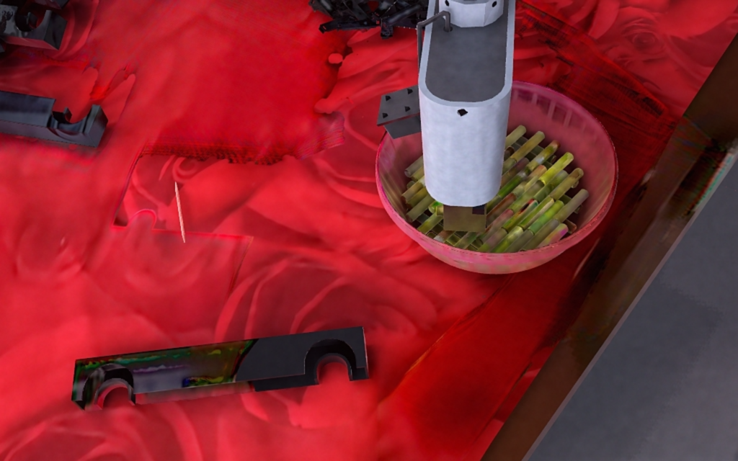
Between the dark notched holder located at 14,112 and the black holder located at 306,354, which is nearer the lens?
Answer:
black holder
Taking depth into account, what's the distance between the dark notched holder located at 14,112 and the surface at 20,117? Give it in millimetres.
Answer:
9
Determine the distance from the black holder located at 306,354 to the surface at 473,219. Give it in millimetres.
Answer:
151
